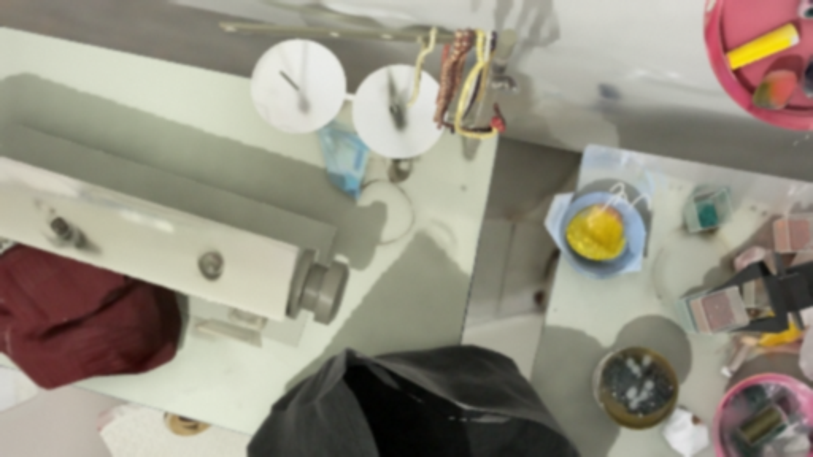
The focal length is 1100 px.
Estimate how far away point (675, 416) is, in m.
1.489
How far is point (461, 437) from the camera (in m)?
1.486
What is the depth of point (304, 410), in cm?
128.9
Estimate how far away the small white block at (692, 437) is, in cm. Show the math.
Physical span ≈ 6.5 cm
Edges: (668, 420), (706, 447)
Apparent span = √((706 − 668)² + (447 − 420)²) = 47 px
Distance from the camera = focal length × physical span / apparent span = 1100 × 6.5 / 47 = 152.1 cm
